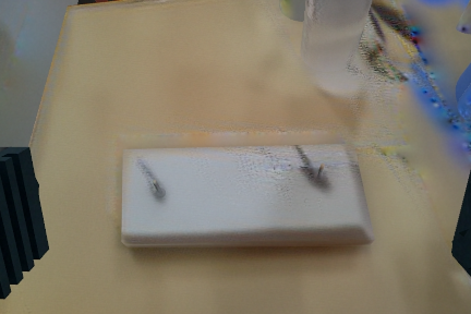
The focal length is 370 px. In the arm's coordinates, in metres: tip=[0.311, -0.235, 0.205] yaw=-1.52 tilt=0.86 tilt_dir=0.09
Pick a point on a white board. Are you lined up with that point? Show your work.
White board: pixel (292, 191)
Spot straight below the gripper: below the image
Error right in the image: about 0.031 m
Error up in the image: about 0.105 m
Image right, in the arm's axes = (cos(yaw), sin(yaw)) = (cos(-1.52), sin(-1.52)) = (0.051, -0.999)
Image up, in the arm's axes = (-sin(yaw), cos(yaw)) = (0.999, 0.051)
Move = error right * image right + error up * image up = 0.031 * (0.051, -0.999) + 0.105 * (0.999, 0.051) = (0.106, -0.026) m
New position = tip + move = (0.311, -0.235) + (0.106, -0.026) = (0.417, -0.261) m
Length of the move = sqrt(0.106^2 + (-0.026)^2) = 0.109 m
Lined up (within 0.02 m)? 0.109 >= 0.02, so no
